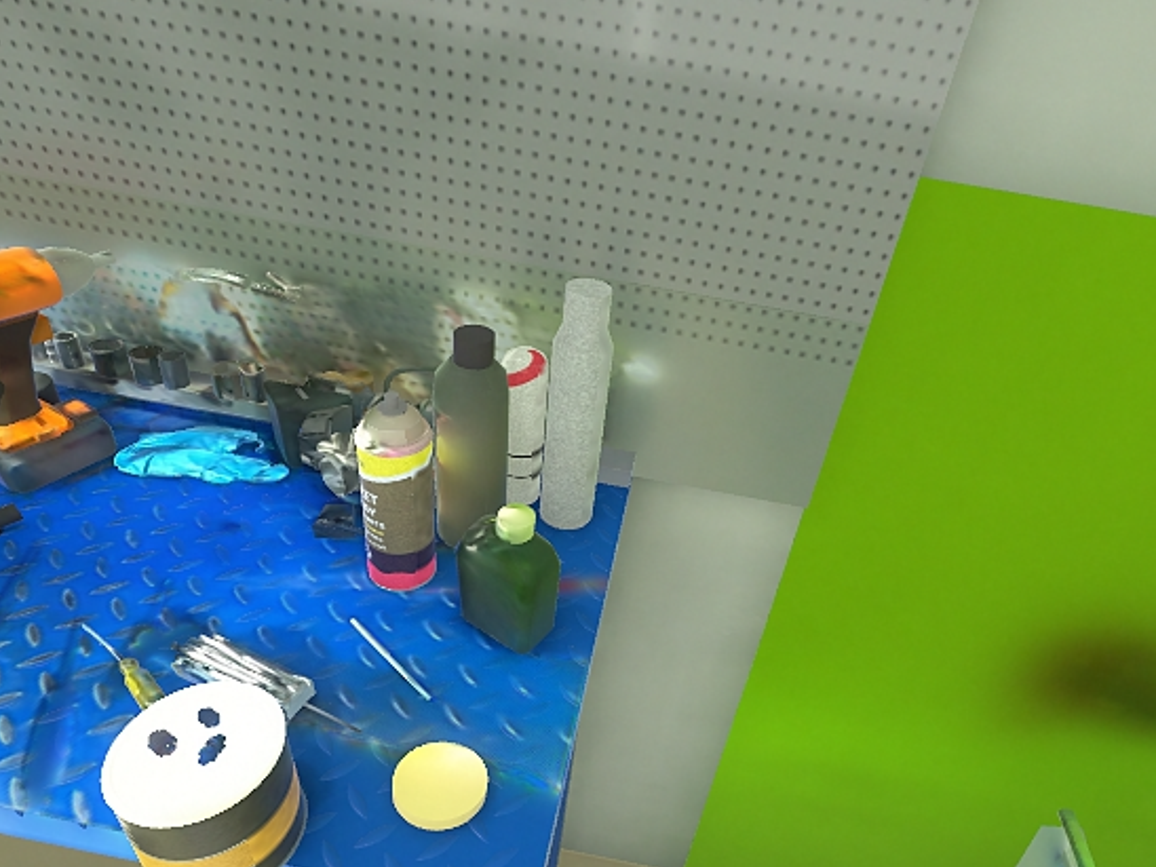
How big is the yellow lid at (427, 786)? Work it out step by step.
Physical span ≈ 6.9 cm
Edge pixels: (392, 786), (486, 786)
Apparent span = 486 - 392 = 94 px
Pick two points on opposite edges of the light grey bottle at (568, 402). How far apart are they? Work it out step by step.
Physical span ≈ 5.7 cm
Edge pixels: (548, 400), (604, 407)
Apparent span = √((604 - 548)² + (407 - 400)²) = 56 px
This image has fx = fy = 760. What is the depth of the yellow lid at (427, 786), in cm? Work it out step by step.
Distance from the camera = focal length × physical span / apparent span = 760 × 6.9 / 94 = 55.8 cm
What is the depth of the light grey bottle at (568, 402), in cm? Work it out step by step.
Distance from the camera = focal length × physical span / apparent span = 760 × 5.7 / 56 = 77.4 cm
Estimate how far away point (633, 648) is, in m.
1.141
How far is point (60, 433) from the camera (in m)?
0.782
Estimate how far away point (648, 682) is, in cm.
117.9
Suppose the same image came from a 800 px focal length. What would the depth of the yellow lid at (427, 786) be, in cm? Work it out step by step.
Distance from the camera = focal length × physical span / apparent span = 800 × 6.9 / 94 = 58.7 cm
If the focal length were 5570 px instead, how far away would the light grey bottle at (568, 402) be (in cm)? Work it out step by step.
Distance from the camera = focal length × physical span / apparent span = 5570 × 5.7 / 56 = 566.9 cm
